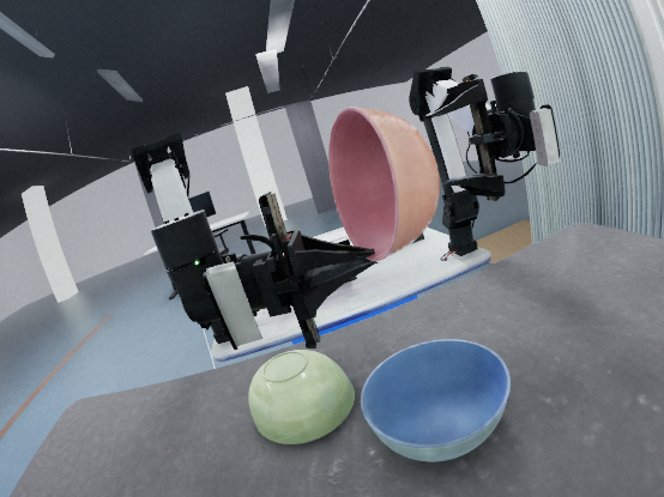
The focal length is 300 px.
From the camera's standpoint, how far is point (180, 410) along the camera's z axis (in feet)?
1.379

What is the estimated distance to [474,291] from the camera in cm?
52.9

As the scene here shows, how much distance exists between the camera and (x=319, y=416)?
32.0 cm

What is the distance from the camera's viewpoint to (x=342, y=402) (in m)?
0.342

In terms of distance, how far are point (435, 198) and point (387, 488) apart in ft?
0.915

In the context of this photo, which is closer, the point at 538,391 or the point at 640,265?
the point at 538,391

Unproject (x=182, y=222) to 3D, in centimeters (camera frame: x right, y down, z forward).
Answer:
(-14.1, -2.4, 26.3)

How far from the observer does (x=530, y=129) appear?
319 mm

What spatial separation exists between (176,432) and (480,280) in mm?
607

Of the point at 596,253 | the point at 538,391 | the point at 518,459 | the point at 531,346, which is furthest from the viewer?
the point at 596,253

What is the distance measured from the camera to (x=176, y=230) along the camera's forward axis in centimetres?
26.1

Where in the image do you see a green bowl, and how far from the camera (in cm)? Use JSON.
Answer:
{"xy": [314, 400], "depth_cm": 32.4}

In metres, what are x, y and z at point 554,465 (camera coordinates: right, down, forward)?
(0.202, 0.204, 0.177)

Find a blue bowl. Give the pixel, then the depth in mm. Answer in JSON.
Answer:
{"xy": [457, 381], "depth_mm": 314}

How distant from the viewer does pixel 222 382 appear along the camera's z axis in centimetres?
48.0

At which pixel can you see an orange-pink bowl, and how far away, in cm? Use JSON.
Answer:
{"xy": [402, 162], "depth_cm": 21.4}

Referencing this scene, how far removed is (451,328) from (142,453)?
525mm

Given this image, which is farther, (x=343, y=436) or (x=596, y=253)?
(x=596, y=253)

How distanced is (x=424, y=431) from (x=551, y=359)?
18.8 centimetres

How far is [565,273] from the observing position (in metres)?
0.456
